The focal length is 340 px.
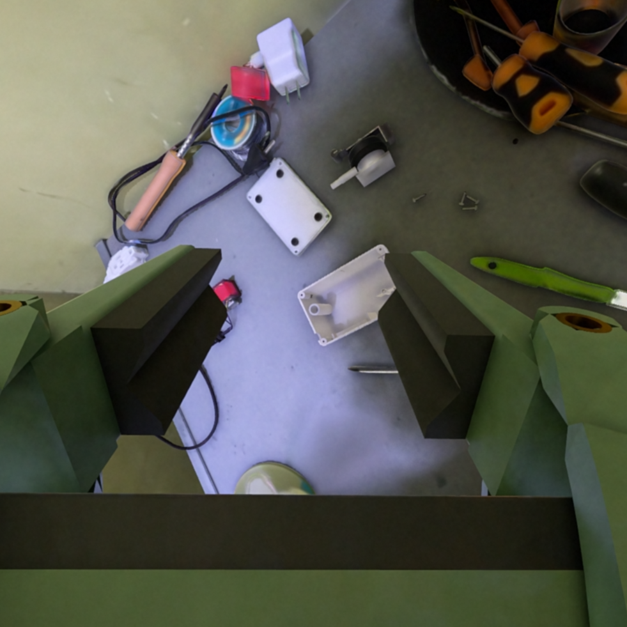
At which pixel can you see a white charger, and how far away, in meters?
[287,46], 0.325 meters

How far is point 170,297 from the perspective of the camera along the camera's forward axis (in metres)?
0.062

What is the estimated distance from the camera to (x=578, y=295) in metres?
0.264

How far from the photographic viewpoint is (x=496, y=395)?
5.1 centimetres

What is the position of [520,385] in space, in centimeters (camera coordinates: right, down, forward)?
(2.8, 1.0, 4.5)

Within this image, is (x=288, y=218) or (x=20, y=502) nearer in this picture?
(x=20, y=502)

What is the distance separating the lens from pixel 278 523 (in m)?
0.023

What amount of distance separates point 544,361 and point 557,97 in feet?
0.980

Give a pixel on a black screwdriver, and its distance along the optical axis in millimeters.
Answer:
(622, 192), 239 millimeters

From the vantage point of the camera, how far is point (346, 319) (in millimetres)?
341

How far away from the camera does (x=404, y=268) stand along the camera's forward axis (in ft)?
0.271

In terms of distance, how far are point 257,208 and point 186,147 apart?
11.3 centimetres

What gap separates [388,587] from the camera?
0.020 metres

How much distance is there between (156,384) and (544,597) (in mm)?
60

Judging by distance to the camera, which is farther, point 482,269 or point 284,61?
point 284,61

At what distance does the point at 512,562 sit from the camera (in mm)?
21

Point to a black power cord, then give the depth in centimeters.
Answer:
[250,167], 36.6 centimeters

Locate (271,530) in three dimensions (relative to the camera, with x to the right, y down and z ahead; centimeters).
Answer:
(-0.3, 1.5, 2.3)

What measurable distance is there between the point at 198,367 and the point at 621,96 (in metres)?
0.321

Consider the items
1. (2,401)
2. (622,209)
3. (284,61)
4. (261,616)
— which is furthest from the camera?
(284,61)
